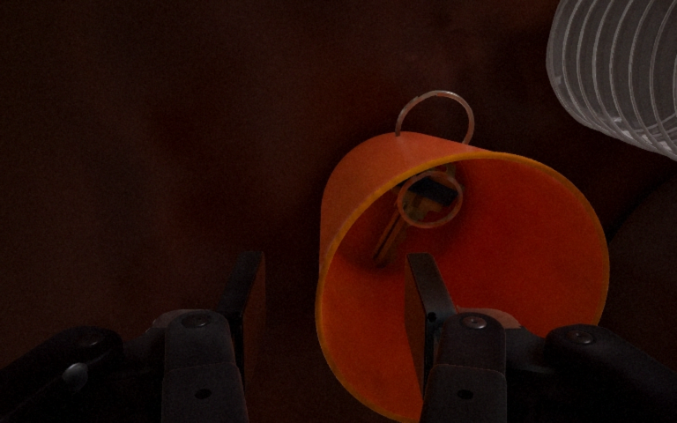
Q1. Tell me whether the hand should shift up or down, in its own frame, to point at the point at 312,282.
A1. down

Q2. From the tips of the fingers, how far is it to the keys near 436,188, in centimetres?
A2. 6.8 centimetres

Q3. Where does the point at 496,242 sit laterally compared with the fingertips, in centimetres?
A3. right by 5.5 centimetres

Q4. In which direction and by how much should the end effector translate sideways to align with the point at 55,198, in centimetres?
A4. left by 9.9 centimetres

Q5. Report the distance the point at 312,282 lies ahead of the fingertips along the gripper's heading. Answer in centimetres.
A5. 7.3 centimetres

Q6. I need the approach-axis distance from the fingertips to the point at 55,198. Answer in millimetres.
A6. 61 millimetres

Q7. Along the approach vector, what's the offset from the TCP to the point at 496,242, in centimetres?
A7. 5.2 centimetres

